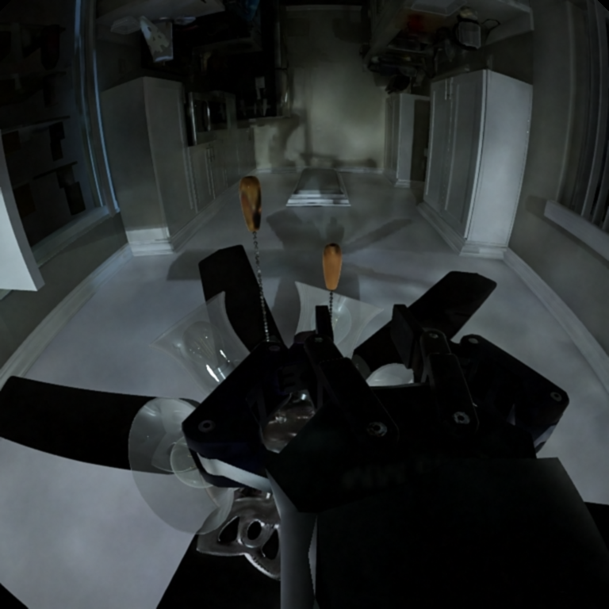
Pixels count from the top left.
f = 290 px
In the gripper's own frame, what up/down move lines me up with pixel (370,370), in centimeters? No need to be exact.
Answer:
Down by 22 centimeters.
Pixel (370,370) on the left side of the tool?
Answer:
Nope.
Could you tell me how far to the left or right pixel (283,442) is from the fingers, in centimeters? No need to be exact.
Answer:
Left by 6 centimeters.
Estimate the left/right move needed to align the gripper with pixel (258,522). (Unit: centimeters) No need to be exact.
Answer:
Left by 9 centimeters.
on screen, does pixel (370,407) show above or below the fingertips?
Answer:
Below.
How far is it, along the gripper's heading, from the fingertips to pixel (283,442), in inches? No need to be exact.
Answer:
About 3 inches.
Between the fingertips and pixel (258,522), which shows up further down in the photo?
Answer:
Pixel (258,522).
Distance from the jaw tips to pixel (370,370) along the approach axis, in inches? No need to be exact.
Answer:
About 10 inches.
